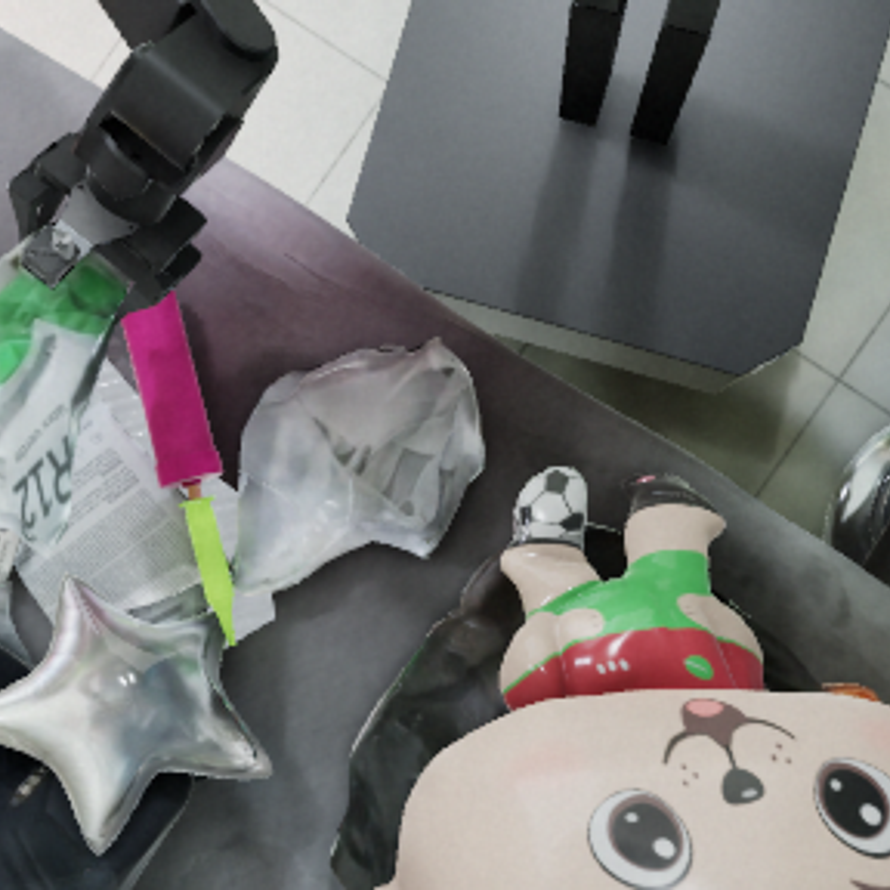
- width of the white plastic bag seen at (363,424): 7.8 inches
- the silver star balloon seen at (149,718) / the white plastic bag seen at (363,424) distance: 10.6 inches
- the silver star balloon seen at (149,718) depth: 34.9 inches
